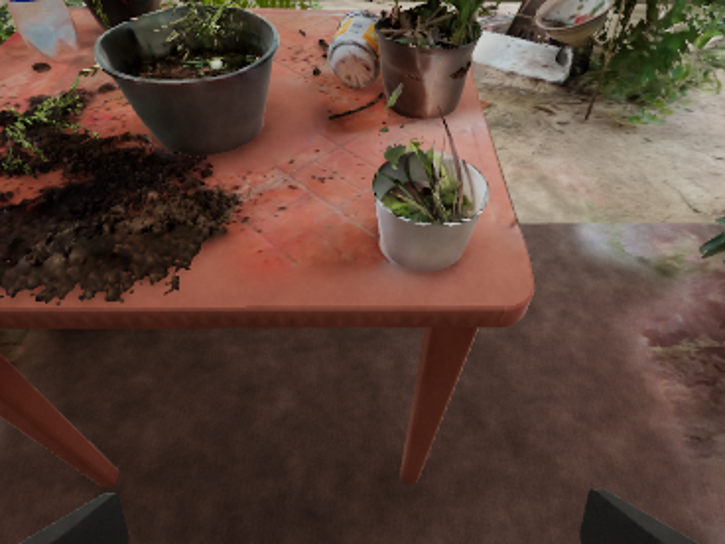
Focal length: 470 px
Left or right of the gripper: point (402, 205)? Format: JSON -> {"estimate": "right"}
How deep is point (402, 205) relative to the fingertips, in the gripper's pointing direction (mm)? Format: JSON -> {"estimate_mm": 433}
